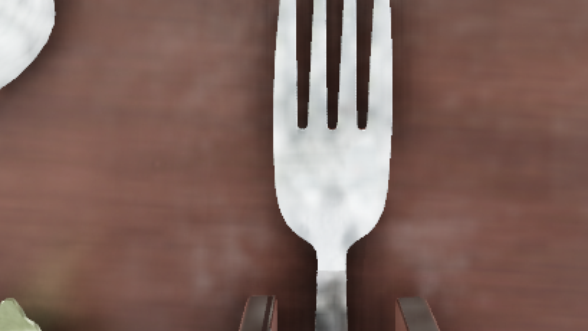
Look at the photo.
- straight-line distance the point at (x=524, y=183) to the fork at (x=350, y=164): 4.1 centimetres
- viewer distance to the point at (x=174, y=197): 20.6 centimetres
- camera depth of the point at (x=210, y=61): 19.9 centimetres
